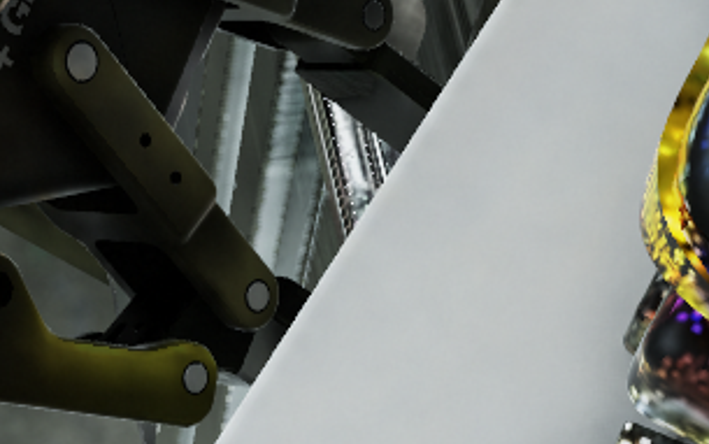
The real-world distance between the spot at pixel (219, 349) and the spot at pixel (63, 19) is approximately 7cm.
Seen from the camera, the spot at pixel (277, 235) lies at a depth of 128cm.
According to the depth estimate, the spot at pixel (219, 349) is 53cm from the camera.
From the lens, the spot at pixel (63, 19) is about 50cm away.
